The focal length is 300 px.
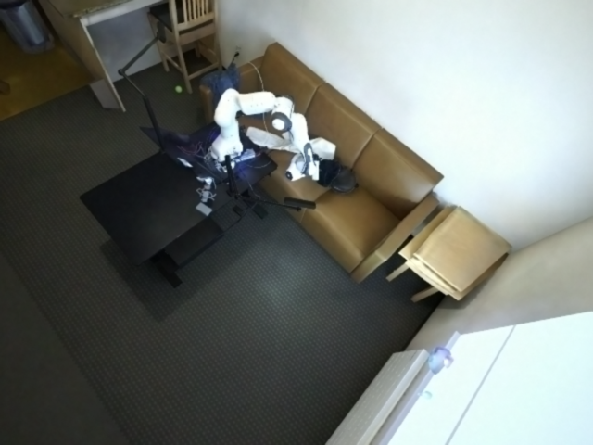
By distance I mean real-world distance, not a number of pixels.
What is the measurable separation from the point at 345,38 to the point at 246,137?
37.55 inches

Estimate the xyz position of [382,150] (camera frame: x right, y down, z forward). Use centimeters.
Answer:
(62.5, -52.4, 220.9)

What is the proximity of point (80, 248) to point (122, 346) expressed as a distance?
85.2cm

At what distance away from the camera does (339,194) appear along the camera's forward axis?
2.414 meters

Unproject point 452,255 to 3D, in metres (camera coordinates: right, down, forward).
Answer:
(1.029, 0.217, 1.995)

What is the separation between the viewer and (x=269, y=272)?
2495 mm

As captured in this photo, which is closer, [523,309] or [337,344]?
[523,309]

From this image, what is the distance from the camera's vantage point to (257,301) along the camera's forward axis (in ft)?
7.797

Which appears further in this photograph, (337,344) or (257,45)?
(257,45)

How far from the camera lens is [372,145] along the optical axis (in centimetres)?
224.9

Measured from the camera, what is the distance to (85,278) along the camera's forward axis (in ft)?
7.479

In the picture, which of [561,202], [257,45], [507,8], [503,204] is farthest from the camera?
[257,45]

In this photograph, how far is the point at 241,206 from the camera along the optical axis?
8.953 feet

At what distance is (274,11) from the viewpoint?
237.4 centimetres

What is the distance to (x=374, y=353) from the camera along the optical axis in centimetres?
232.5

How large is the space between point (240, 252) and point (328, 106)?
1369 mm

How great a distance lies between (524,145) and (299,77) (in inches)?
63.33
